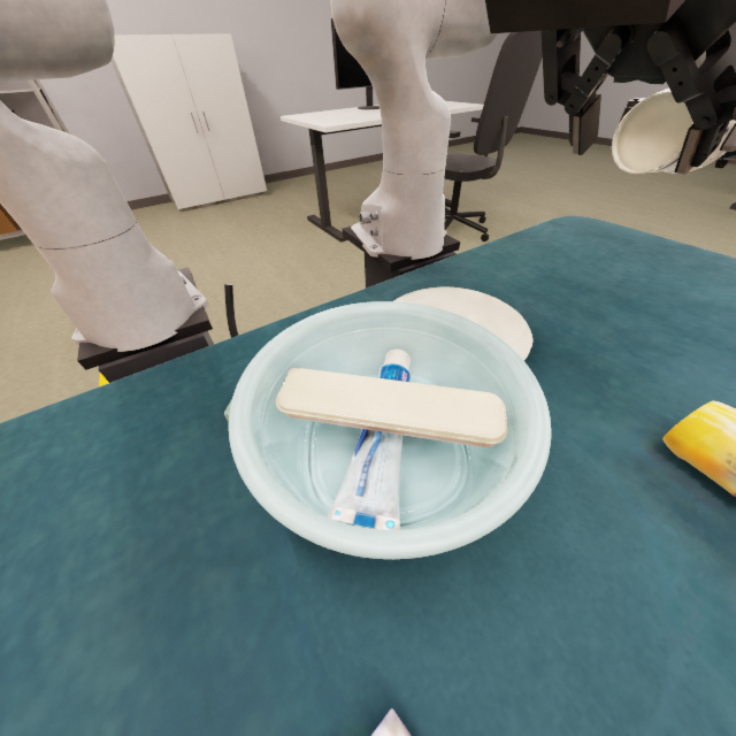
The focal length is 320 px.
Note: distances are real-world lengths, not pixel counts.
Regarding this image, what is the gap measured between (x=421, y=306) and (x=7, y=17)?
0.432 m

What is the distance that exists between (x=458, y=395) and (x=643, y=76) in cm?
24.6

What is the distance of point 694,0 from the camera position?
16.5 cm

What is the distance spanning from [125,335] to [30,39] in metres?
0.291

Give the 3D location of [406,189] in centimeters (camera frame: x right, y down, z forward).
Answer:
(6.6, -30.6, 54.5)

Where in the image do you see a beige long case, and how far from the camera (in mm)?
(334, 395), 289 mm

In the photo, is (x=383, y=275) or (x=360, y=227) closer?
(x=383, y=275)

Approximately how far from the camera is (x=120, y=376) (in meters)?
0.458

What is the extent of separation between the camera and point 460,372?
349 millimetres

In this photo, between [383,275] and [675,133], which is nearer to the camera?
[675,133]

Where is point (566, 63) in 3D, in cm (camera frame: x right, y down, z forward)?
(15.5, -23.8, 24.9)

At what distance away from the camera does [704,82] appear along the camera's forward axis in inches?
7.34

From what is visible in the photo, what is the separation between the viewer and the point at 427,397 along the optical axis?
11.14 inches

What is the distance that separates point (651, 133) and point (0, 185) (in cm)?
58.8

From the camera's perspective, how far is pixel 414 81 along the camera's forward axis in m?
0.441

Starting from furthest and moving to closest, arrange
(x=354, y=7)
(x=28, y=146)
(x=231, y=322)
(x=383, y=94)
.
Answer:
(x=231, y=322)
(x=383, y=94)
(x=354, y=7)
(x=28, y=146)

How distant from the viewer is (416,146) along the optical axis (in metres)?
0.501

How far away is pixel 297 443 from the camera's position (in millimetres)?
325
